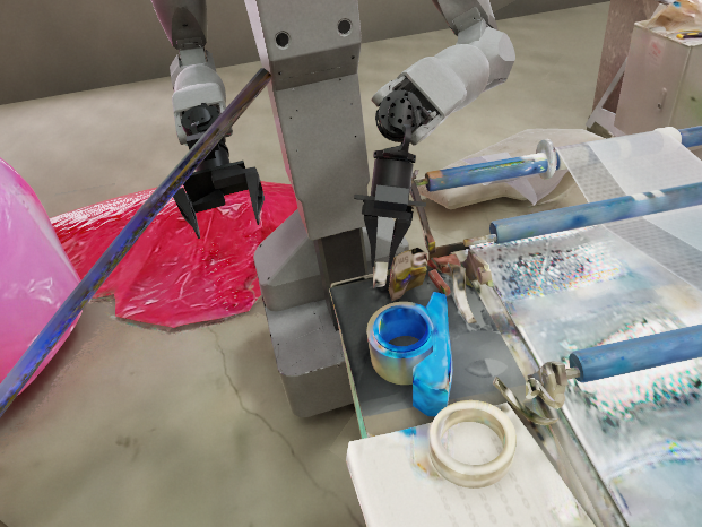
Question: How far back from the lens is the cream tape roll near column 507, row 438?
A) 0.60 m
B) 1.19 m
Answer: A)

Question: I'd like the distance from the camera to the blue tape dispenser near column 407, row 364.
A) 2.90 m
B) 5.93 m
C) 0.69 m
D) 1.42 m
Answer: C)

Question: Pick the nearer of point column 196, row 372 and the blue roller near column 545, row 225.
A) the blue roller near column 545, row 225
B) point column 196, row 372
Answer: A)

